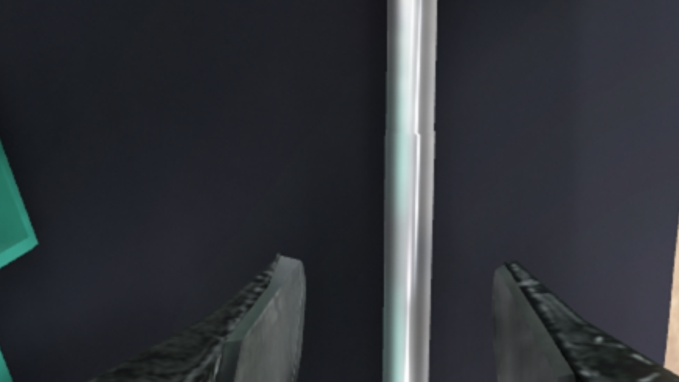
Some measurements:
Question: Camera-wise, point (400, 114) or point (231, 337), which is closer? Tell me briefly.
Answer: Of point (231, 337) and point (400, 114), the one nearer the lens is point (231, 337).

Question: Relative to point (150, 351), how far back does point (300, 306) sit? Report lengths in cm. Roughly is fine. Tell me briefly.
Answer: With point (150, 351) set to zero depth, point (300, 306) sits at 5 centimetres.

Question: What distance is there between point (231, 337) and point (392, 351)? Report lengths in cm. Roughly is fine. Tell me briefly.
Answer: Going straight from point (231, 337) to point (392, 351) covers 7 centimetres.

